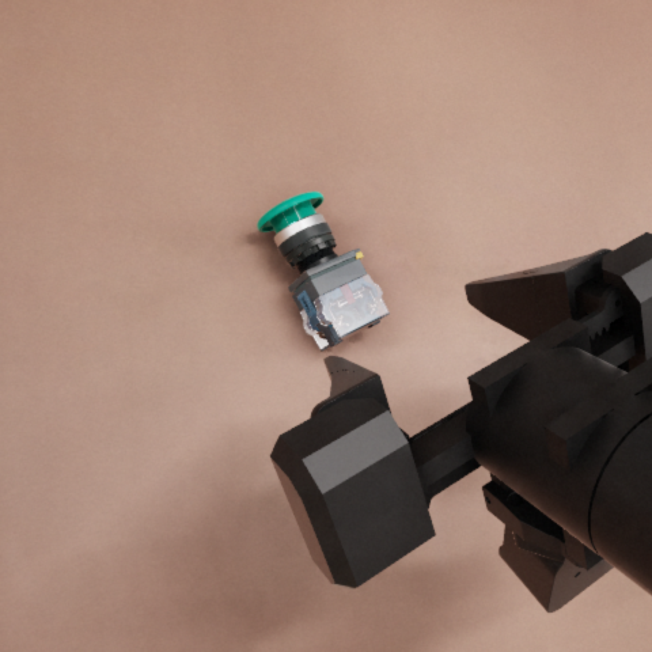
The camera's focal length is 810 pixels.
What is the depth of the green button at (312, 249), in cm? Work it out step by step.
Real size ≈ 7.7 cm
Edges: (287, 199), (355, 333)
Apparent size = √((355 − 287)² + (333 − 199)²) = 150 px
Distance = focal length × real size ÷ apparent size = 810 × 7.7 ÷ 150 = 41.6 cm
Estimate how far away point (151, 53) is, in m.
0.45
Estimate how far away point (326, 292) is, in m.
0.42
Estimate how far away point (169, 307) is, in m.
0.41
